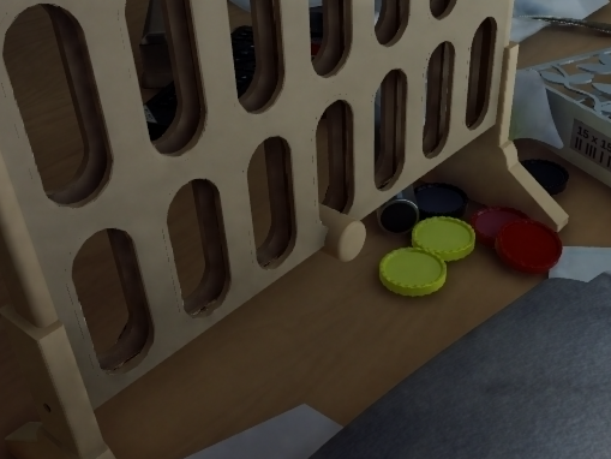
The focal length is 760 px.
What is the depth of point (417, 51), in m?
0.303
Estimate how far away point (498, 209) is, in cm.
40.3
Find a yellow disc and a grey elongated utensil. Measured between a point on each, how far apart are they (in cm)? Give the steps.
Yellow disc: pixel (451, 230), depth ≈ 39.1 cm
Grey elongated utensil: pixel (607, 29), depth ≈ 59.0 cm
Difference across the image ≈ 22.8 cm
Depth difference = 59.0 − 39.1 = 19.9 cm
Total distance = √(difference across the image² + depth difference²) = √(22.8² + 19.9²) = 30.3 cm
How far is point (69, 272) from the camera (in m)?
0.212
